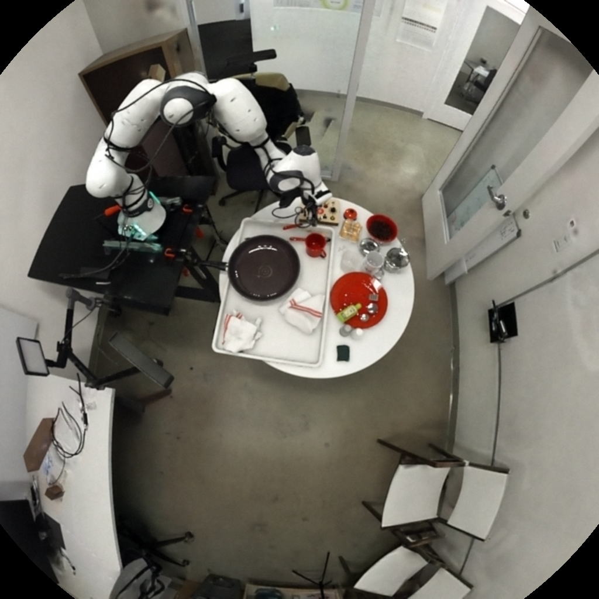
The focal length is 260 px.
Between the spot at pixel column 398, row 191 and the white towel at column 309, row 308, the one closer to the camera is the white towel at column 309, row 308.
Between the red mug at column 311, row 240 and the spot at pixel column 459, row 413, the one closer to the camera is the red mug at column 311, row 240.
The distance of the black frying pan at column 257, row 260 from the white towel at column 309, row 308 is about 0.325 m.
